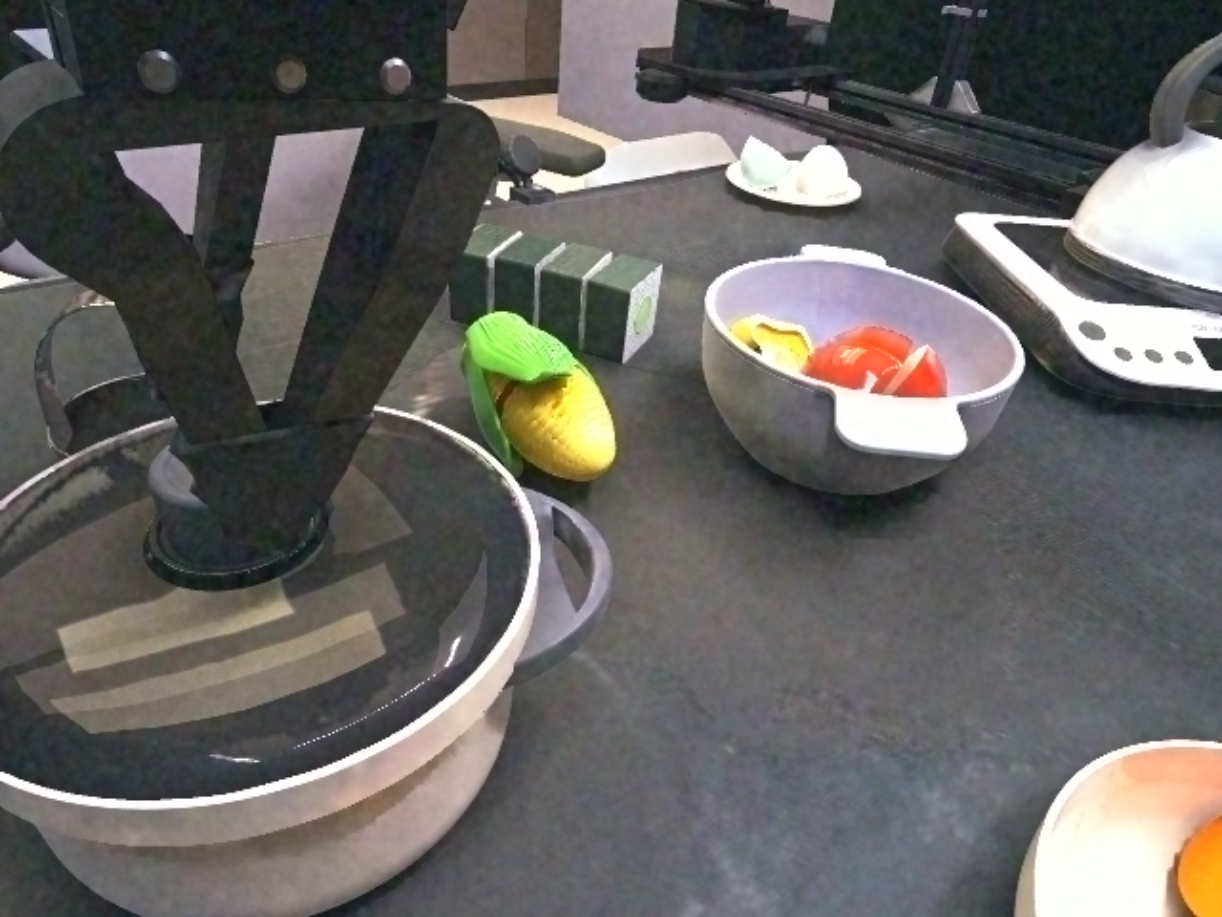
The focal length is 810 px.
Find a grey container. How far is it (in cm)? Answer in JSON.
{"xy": [841, 281], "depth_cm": 35.3}
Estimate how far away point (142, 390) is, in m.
0.271
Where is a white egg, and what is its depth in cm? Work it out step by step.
Location: (816, 182)
Edges: (821, 145), (821, 196)
Span in pixels = 196 - 145 = 51 px
Actual span ≈ 3.6 cm
Depth = focal length × actual span / span in pixels = 810 × 3.6 / 51 = 57.2 cm
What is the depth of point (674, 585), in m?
0.255
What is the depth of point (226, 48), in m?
0.080
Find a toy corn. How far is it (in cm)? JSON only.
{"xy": [516, 339], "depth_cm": 28.2}
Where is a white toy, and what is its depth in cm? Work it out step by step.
Location: (766, 159)
Edges: (740, 152), (782, 180)
Span in pixels = √((782 - 740)² + (180 - 152)²) = 50 px
Actual span ≈ 3.6 cm
Depth = focal length × actual span / span in pixels = 810 × 3.6 / 50 = 58.3 cm
